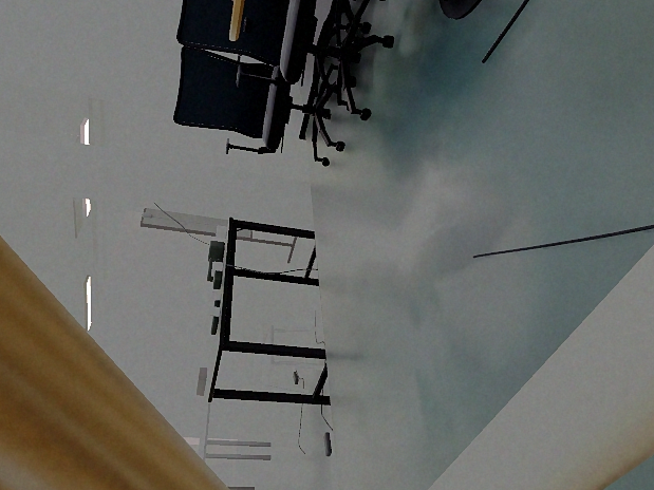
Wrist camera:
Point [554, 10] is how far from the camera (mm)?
1261 millimeters

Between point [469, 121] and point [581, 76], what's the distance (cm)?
50.4 centimeters

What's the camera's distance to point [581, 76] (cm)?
112.8 centimeters

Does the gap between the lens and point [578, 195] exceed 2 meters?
no

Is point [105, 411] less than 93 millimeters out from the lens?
yes

